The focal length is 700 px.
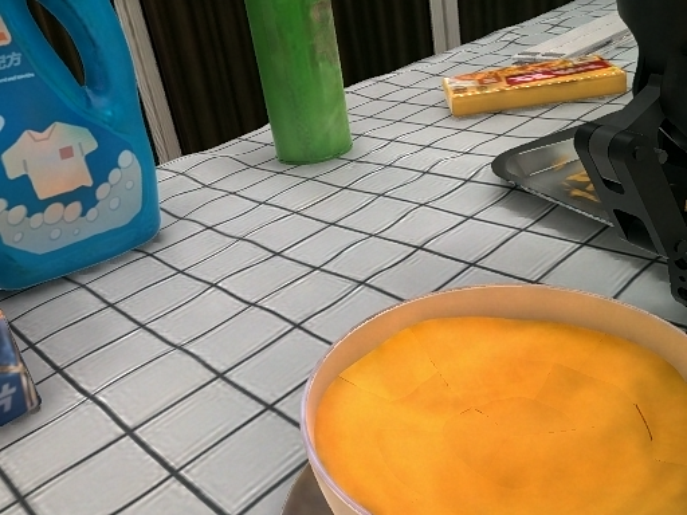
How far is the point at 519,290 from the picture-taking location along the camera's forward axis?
0.241m

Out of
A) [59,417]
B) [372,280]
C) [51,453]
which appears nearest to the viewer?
[51,453]

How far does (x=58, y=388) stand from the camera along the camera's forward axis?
1.112 feet

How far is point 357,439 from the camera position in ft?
0.652

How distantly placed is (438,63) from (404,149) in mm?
297

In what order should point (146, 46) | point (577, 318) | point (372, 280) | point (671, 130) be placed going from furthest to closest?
point (146, 46)
point (372, 280)
point (671, 130)
point (577, 318)

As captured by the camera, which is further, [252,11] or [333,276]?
[252,11]

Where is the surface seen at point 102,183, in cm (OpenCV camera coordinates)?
(-15.1, -4.7, 44.1)

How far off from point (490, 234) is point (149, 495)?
237mm

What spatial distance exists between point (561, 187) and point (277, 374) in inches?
9.20

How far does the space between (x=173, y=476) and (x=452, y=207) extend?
25.3 cm

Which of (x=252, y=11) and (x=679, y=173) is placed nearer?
(x=679, y=173)

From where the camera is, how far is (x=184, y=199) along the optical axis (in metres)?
0.540

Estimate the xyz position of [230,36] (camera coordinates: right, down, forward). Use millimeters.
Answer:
(-192, -375, 1192)

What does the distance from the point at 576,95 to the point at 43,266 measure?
44.9 centimetres

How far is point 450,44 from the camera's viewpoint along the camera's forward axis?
115.7 cm

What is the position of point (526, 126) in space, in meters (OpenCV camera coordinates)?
(0.150, -0.107, 0.575)

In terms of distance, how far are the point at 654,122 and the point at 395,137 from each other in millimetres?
365

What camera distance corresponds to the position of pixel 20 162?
41.2cm

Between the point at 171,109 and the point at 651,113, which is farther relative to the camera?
the point at 171,109

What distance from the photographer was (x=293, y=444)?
0.276 meters

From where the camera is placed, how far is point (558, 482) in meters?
0.184

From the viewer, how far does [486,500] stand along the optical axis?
17.8cm
